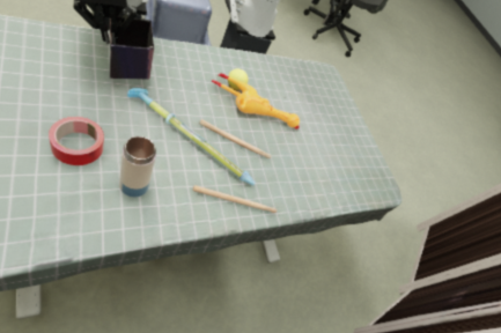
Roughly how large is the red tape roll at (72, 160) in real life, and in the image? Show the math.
Actual size ≈ 11.3 cm
Edge pixels: (76, 116), (76, 165)
Size in pixels = 165 - 116 = 49 px
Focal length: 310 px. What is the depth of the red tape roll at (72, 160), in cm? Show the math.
Depth = focal length · actual size / size in pixels = 310 · 11.3 / 49 = 71.5 cm
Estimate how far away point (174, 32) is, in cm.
122.0
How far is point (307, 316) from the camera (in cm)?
154.7
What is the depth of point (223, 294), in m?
1.432
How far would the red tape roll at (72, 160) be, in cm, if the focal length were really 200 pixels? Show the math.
Depth = focal length · actual size / size in pixels = 200 · 11.3 / 49 = 46.1 cm
